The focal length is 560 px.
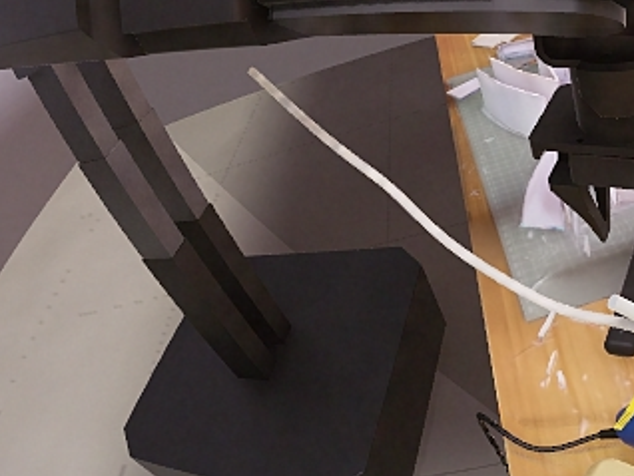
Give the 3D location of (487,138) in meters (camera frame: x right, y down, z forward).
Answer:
(0.188, -0.111, 0.589)

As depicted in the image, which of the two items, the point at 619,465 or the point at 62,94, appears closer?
the point at 619,465

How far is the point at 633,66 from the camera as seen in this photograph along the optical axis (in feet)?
0.710

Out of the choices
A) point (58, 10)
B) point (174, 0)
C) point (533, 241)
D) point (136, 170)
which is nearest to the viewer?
point (174, 0)

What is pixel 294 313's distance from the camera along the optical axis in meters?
1.232

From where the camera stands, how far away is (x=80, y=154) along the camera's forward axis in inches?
32.31

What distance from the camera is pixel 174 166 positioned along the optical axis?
93.1 centimetres

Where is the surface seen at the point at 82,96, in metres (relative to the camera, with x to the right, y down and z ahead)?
(-0.356, -0.198, 0.764)

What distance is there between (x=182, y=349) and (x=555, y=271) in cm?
105.1

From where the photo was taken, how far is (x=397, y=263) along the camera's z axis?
121.2 cm

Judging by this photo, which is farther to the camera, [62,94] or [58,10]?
[62,94]

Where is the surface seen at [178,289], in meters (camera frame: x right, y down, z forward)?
(-0.250, 0.093, 0.978)

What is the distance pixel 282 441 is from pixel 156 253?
40.2 centimetres

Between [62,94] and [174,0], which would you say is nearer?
[174,0]

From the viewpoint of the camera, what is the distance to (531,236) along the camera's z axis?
0.452 metres

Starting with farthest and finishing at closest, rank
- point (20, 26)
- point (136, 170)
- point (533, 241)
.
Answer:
point (136, 170) > point (533, 241) > point (20, 26)

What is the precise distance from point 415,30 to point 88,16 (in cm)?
17.2

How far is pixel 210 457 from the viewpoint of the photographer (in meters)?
1.023

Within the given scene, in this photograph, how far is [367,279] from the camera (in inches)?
47.82

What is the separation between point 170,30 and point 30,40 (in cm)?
13.4

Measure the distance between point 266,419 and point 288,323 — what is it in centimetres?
22.9

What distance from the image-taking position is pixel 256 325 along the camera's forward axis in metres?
1.157

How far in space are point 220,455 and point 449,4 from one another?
1000 millimetres
